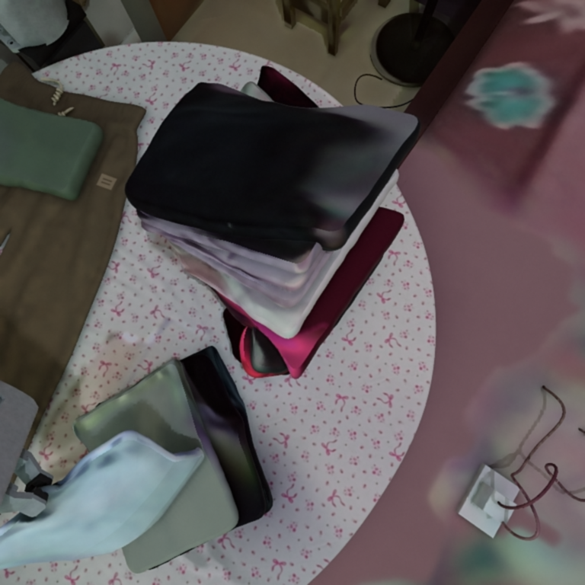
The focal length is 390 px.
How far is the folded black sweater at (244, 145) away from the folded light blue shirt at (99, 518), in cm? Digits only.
50.6
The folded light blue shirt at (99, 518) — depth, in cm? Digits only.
45.2
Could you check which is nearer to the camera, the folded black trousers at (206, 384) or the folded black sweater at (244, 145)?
folded black sweater
